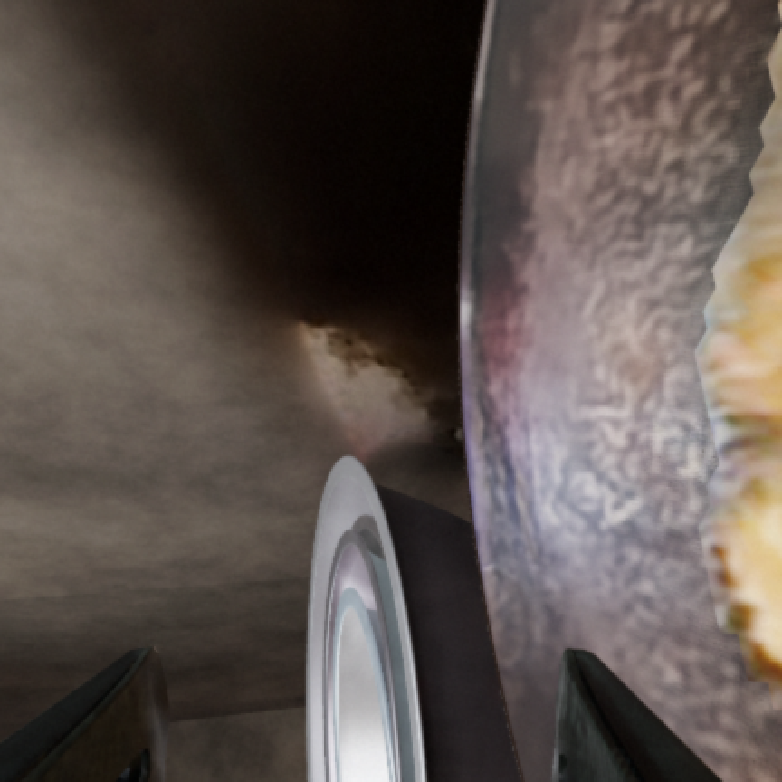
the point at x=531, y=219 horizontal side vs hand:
right
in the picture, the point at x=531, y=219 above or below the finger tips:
above
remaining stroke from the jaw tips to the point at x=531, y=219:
11.7 in
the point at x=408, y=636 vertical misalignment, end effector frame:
down 9.8 in
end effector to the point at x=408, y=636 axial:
10.9 in
